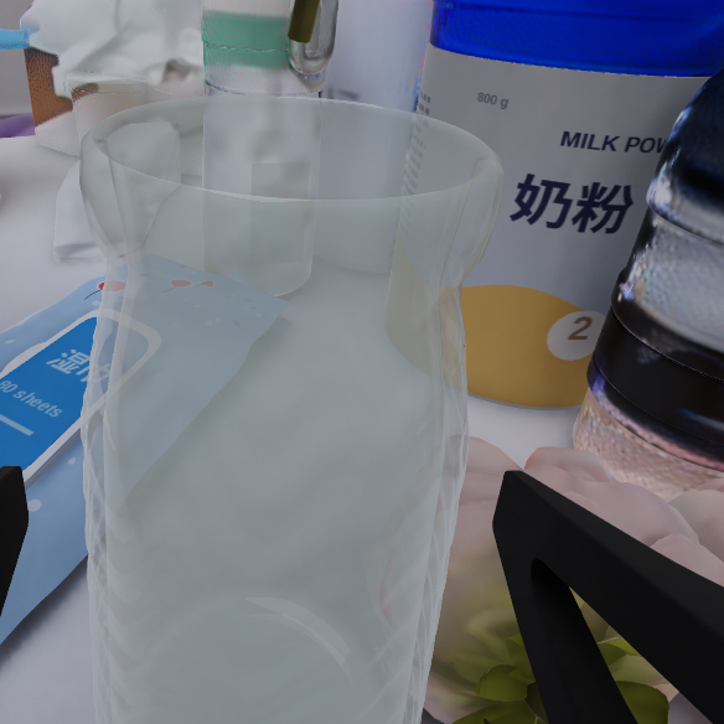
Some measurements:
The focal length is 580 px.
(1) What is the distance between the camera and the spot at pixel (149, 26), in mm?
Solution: 447 millimeters, roughly.
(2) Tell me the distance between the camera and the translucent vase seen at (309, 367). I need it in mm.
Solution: About 65 millimeters from the camera.
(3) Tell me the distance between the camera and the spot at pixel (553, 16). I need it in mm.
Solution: About 201 millimeters.
